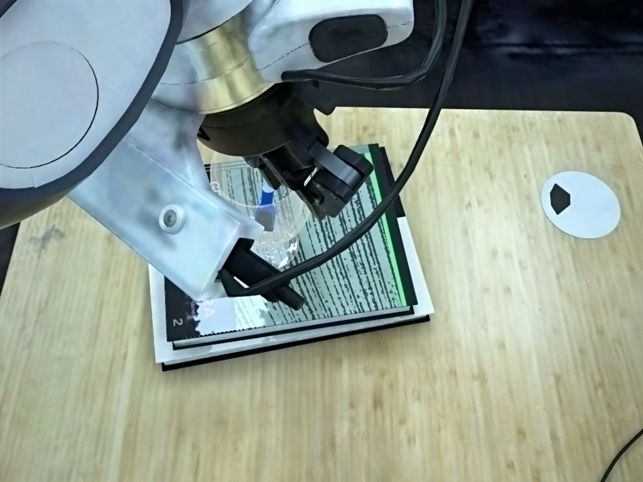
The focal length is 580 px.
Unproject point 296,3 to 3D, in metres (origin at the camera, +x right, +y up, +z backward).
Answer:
(-0.009, 0.089, -0.217)

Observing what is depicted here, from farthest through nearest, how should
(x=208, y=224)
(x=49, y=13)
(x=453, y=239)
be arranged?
(x=453, y=239), (x=208, y=224), (x=49, y=13)

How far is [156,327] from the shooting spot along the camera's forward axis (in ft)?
1.87

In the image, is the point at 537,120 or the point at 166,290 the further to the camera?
the point at 537,120

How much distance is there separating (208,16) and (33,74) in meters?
0.08

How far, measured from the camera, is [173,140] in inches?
9.56

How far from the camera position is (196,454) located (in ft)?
1.79

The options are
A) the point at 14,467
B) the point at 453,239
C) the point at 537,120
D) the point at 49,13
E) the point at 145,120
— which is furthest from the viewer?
the point at 537,120

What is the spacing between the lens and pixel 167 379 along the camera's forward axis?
0.58 meters

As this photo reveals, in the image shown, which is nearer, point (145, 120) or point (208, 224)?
point (208, 224)

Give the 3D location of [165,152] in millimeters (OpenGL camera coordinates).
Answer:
(-65, 37, -241)

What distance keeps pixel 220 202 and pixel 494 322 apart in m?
0.46

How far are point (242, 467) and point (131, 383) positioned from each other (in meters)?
0.14

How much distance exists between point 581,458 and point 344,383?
0.24m

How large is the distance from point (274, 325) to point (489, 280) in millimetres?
252

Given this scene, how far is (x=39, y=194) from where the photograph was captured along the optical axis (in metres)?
0.15

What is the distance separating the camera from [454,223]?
26.37 inches

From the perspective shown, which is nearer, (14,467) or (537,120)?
(14,467)

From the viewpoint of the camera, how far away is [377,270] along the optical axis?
0.57 metres

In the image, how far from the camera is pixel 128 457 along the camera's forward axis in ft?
1.78

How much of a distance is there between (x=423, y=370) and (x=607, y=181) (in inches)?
13.37

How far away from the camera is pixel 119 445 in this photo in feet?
1.80

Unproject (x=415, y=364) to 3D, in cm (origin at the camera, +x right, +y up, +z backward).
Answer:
(9.7, -12.8, -59.2)
